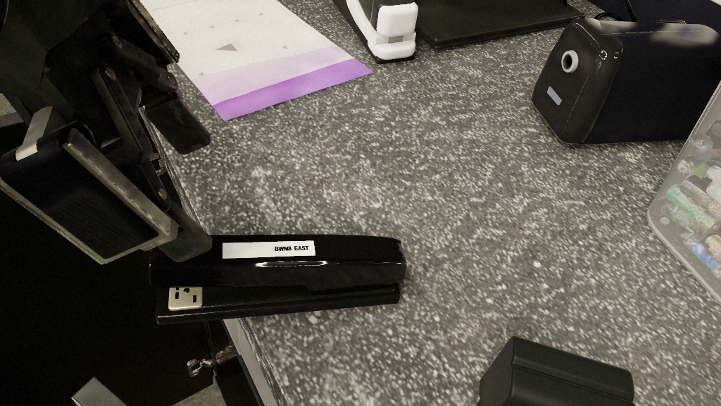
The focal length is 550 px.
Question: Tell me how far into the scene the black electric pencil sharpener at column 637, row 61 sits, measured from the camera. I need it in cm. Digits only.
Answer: 48.6

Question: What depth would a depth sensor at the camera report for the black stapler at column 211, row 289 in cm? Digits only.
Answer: 37.7

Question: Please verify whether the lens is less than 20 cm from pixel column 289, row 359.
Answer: no

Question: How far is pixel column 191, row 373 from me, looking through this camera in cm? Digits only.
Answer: 103.5

